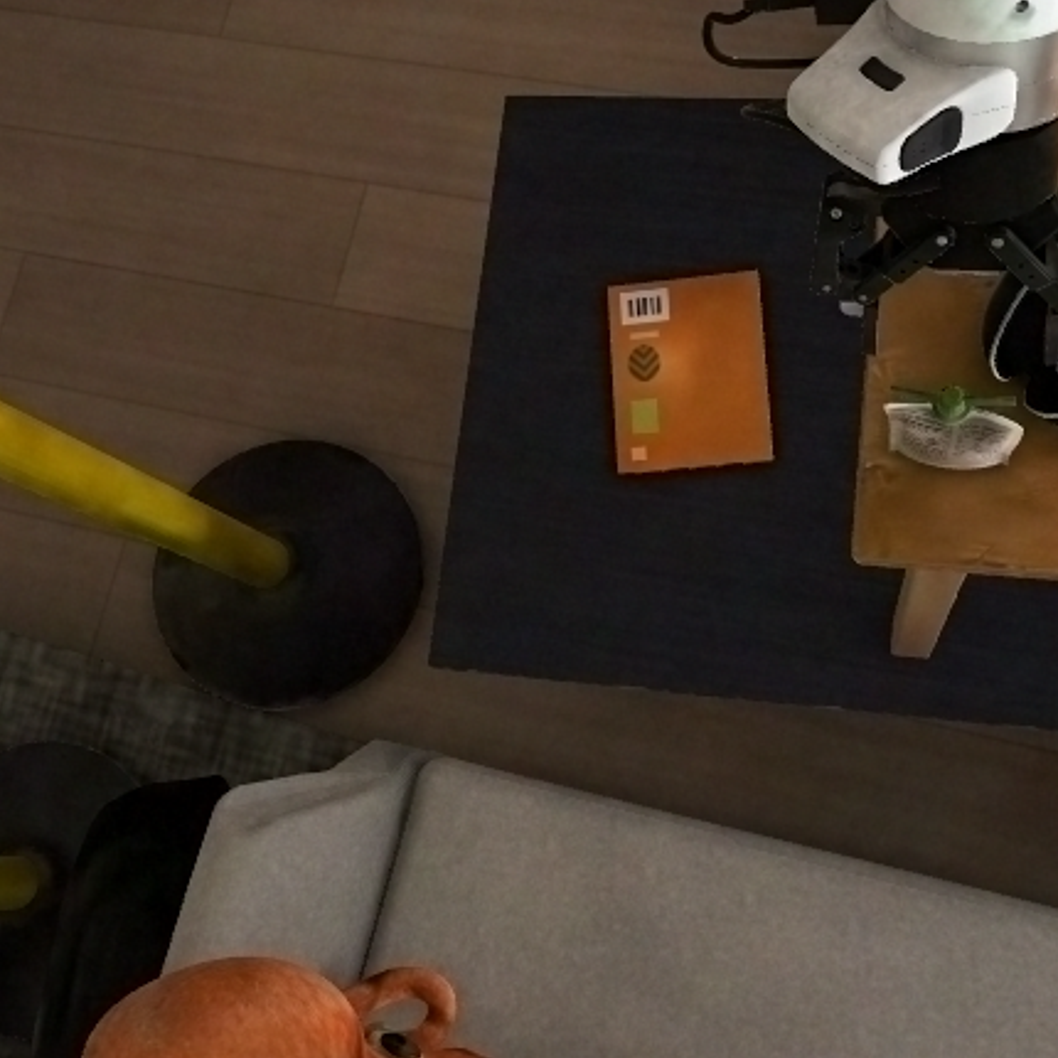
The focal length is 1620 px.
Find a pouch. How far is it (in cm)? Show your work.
Location: (906, 429)
Edges: (890, 428), (1018, 444)
Size in pixels = sqrt((1018 - 890)^2 + (444 - 428)^2) = 129 px
True size: about 7.3 cm
Depth = focal length * true size / size in pixels = 1620 * 7.3 / 129 = 91.7 cm
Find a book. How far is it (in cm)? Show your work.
Location: (660, 370)
Edges: (680, 278), (695, 467)
Size in pixels = sqrt((695 - 680)^2 + (467 - 278)^2) = 190 px
True size: about 19.4 cm
Depth = focal length * true size / size in pixels = 1620 * 19.4 / 190 = 165.4 cm
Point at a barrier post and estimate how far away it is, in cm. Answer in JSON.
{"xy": [308, 554], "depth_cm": 199.4}
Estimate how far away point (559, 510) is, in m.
1.584
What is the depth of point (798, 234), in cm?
160.2
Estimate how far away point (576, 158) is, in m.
1.674
